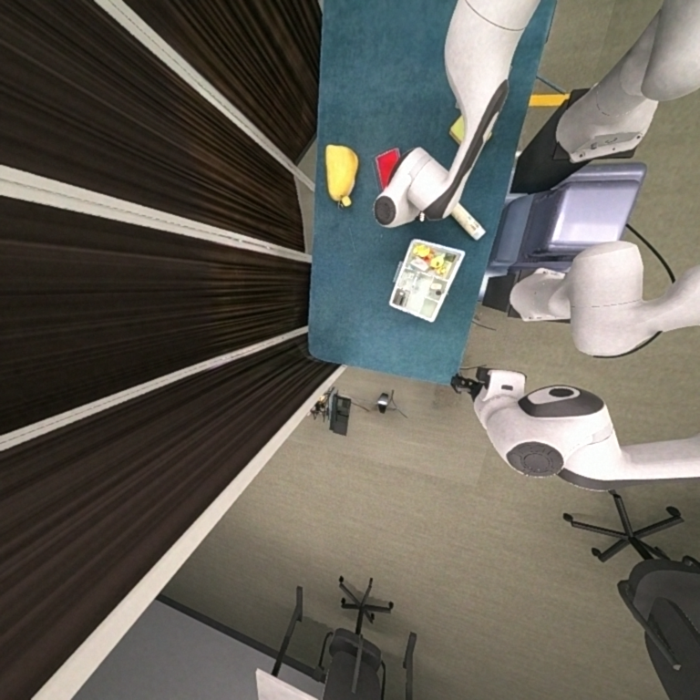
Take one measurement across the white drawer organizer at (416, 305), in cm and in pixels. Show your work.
True size ~ 18.5 cm
Opposite edges: (398, 266), (449, 287)
Size in the image = sqrt((449 - 398)**2 + (287 - 266)**2) = 55 px
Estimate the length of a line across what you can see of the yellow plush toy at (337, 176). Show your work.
True size ~ 10.3 cm
Opposite edges: (326, 176), (354, 176)
Size in the image = 354 - 326 = 28 px
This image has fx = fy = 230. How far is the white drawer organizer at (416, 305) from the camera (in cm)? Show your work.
Depth = focal length * true size / size in the image = 230 * 18.5 / 55 = 77.4 cm
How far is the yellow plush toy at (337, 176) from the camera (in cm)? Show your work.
Depth = focal length * true size / size in the image = 230 * 10.3 / 28 = 84.6 cm
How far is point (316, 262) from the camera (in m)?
1.008
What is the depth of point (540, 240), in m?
0.801
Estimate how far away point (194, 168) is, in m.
0.751
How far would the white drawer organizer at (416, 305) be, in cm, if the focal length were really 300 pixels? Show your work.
Depth = focal length * true size / size in the image = 300 * 18.5 / 55 = 100.9 cm
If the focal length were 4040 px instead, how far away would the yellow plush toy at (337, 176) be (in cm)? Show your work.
Depth = focal length * true size / size in the image = 4040 * 10.3 / 28 = 1486.1 cm
